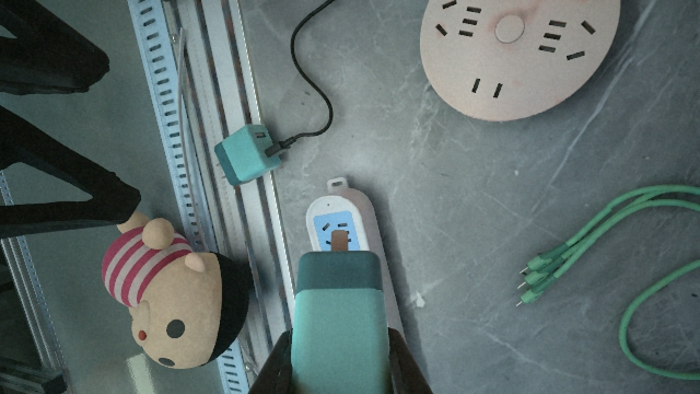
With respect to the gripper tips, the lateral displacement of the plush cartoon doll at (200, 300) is twelve centimetres left.
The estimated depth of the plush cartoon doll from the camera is twenty-seven centimetres.
